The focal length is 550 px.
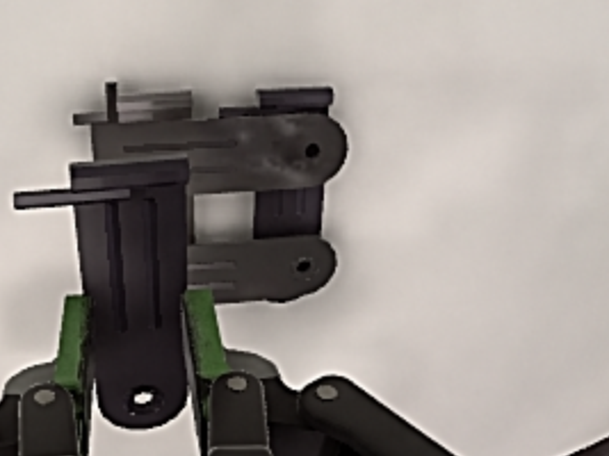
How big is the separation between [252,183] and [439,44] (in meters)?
0.100

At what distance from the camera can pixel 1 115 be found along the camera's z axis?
183mm

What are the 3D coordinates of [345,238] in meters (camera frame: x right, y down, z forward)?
(0.019, 0.005, 0.252)

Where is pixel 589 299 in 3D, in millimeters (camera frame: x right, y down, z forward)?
(190, 53, 335)

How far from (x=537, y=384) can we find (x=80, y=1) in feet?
1.183

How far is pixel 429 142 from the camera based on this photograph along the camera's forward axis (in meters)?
0.243

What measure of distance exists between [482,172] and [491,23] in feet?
0.228

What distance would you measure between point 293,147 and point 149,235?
85mm

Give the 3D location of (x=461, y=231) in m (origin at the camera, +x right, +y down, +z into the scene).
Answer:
(0.079, 0.004, 0.272)

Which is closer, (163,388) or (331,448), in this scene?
(331,448)

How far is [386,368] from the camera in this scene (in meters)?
0.300

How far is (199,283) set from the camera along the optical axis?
0.754ft

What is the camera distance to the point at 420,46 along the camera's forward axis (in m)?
0.222

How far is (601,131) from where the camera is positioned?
276 millimetres

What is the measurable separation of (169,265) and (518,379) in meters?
0.283

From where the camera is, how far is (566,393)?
37.8 centimetres

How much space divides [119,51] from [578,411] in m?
0.421

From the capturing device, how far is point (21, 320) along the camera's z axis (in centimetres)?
22.6

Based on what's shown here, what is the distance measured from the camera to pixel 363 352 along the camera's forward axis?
289 mm
